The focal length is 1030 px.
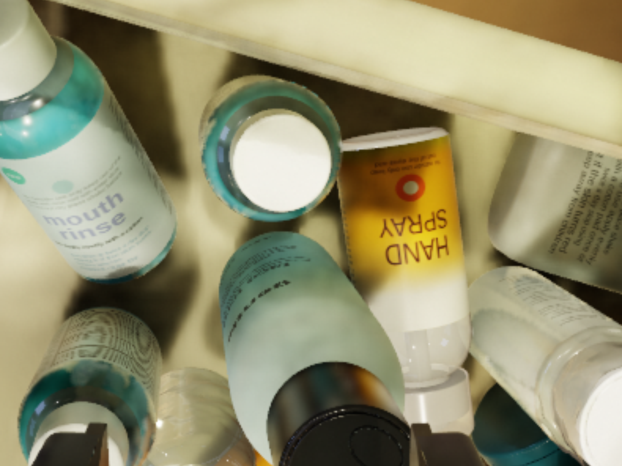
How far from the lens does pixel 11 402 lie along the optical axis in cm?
32.7

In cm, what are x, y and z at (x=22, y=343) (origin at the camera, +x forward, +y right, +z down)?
(32.4, -9.1, 3.5)

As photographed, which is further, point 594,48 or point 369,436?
point 594,48

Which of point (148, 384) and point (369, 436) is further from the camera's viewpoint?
point (148, 384)

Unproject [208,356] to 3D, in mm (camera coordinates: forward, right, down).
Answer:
(332, -33, 40)

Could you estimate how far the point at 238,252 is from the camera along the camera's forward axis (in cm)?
31.7

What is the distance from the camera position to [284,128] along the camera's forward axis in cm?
23.2

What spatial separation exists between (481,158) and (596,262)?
0.049 metres

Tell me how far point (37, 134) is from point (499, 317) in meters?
0.140

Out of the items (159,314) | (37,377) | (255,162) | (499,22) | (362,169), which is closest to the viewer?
(255,162)

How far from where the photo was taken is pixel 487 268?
0.338m

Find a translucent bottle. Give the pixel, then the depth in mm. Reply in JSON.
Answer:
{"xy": [506, 321], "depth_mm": 294}

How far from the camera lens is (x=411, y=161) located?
0.293 metres

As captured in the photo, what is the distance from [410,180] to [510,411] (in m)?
0.085

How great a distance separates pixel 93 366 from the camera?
0.262m

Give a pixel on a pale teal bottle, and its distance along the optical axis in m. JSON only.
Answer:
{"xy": [259, 288], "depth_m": 0.259}

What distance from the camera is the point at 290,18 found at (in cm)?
15.6

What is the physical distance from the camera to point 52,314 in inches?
12.73
